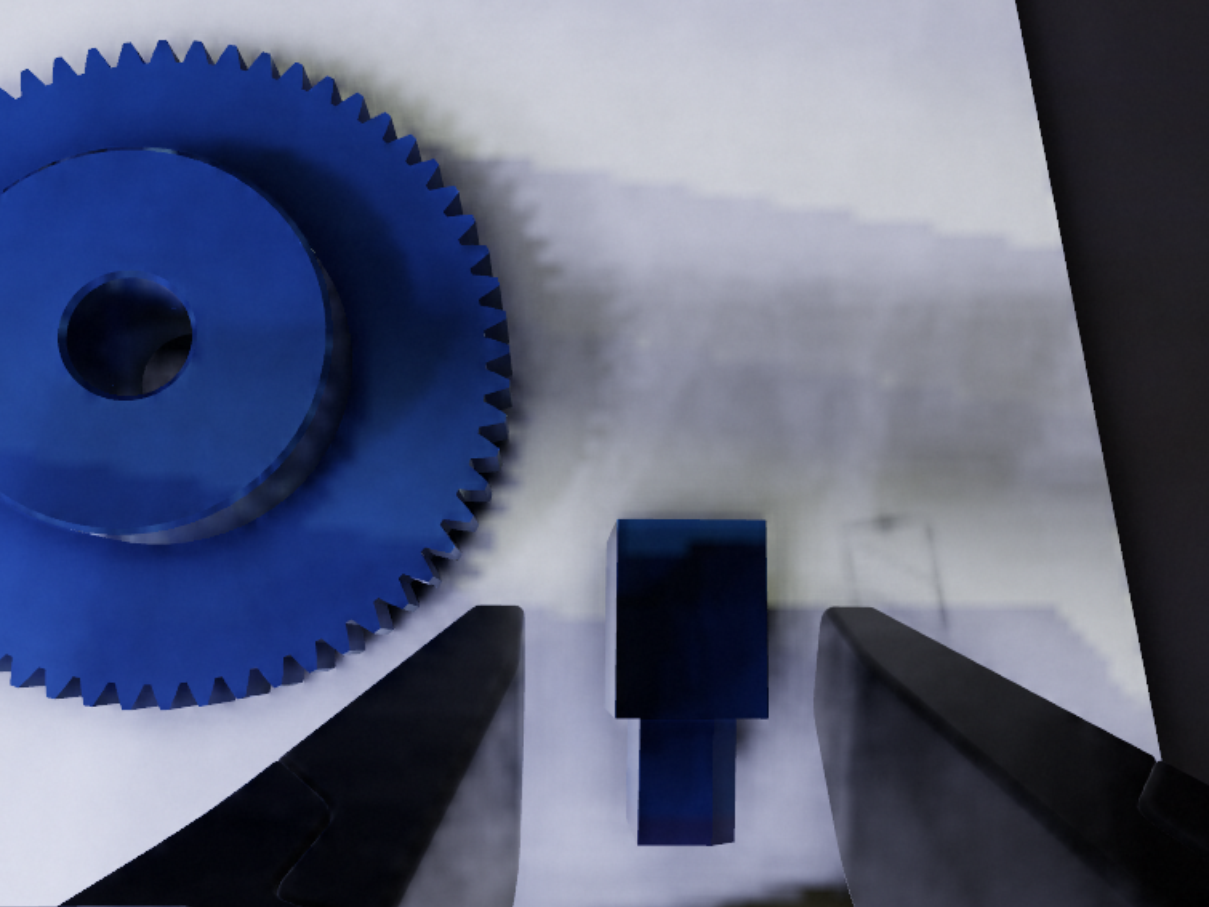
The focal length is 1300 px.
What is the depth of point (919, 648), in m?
0.095
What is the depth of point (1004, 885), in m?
0.072
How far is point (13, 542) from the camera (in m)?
0.115
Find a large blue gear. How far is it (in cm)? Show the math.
Location: (93, 539)
Edge pixels: (122, 45), (191, 706)
Apparent size = √((191 - 122)² + (706 - 45)²) = 665 px
Real size ≈ 6.2 cm
Depth = focal length · real size / apparent size = 1300 · 6.2 / 665 = 12.1 cm
